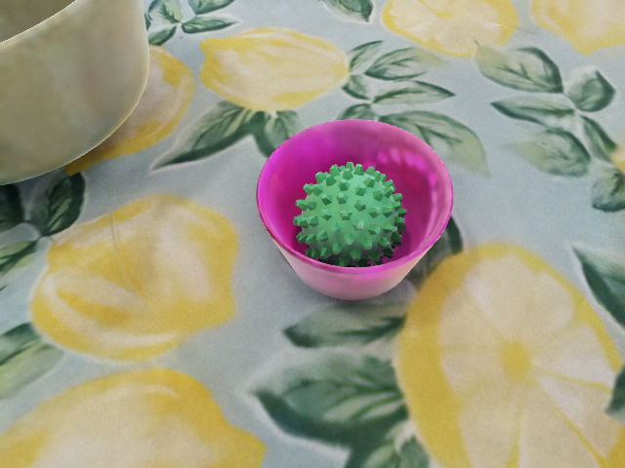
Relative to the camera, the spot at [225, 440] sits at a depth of 11.5 cm.
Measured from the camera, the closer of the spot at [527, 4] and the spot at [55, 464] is the spot at [55, 464].
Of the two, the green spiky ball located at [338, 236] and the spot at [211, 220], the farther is the spot at [211, 220].
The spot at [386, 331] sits 13.4 cm from the camera.
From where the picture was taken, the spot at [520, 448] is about 11.4 cm away.
